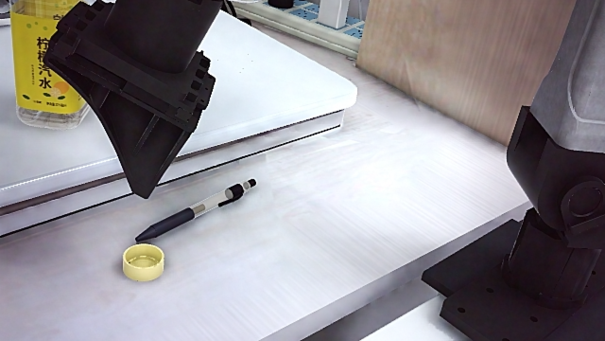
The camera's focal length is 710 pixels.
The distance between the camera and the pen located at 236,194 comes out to 652 millimetres.
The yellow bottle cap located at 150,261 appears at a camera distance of 560 millimetres.
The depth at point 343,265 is 593 millimetres.
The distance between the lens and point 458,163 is 779 millimetres.
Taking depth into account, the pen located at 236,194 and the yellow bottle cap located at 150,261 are 120 millimetres apart.
